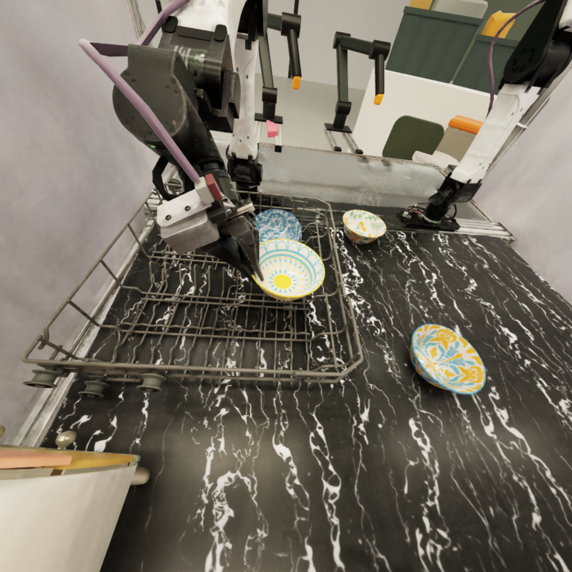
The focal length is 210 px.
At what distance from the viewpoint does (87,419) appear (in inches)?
11.88

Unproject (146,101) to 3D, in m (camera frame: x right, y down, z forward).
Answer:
(-0.111, -0.147, 0.170)

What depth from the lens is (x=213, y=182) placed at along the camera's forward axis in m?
0.162

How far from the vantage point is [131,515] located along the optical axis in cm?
25.2

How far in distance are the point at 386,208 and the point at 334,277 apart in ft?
1.376

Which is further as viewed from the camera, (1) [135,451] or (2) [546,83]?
(2) [546,83]

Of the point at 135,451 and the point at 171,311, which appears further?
the point at 171,311

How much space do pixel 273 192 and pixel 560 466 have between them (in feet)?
2.854

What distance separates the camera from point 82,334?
334 millimetres

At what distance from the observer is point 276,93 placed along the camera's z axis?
3.388ft

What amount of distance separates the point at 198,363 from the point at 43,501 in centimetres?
23.3

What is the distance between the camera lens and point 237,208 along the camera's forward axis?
23.3cm

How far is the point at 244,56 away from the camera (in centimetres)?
37.9

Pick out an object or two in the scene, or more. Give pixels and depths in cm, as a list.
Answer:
- cream bowl (374,226): 62.1 cm
- dark wire dish rack (45,375): 25.0 cm

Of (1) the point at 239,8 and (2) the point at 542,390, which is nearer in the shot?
(1) the point at 239,8

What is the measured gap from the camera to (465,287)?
0.556 meters

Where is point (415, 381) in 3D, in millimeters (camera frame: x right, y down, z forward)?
(237, 174, 390)

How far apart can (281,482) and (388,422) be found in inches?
7.34
